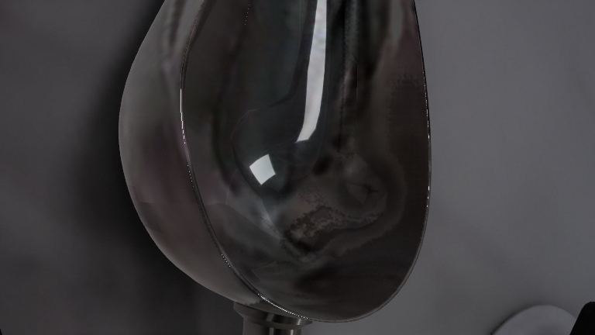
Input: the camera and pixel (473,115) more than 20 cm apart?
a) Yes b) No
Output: a
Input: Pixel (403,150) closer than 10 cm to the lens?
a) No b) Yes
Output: a
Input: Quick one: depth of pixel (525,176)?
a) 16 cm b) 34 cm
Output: b
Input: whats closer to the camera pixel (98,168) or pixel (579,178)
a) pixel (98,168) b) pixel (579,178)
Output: a
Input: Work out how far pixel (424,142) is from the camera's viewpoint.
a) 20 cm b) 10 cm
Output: a
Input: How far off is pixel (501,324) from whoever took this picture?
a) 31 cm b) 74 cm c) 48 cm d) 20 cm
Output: a
